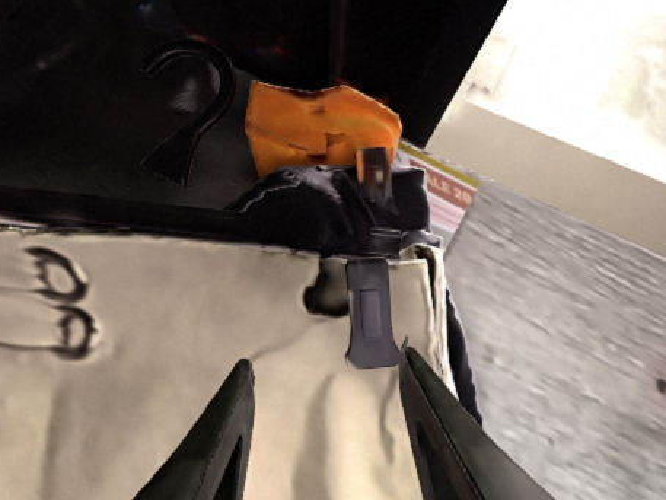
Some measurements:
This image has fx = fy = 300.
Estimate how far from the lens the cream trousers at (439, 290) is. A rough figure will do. 19 centimetres
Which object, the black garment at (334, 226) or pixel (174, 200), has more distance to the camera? pixel (174, 200)
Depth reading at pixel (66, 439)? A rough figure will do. 19 centimetres
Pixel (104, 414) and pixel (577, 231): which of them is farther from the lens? pixel (577, 231)
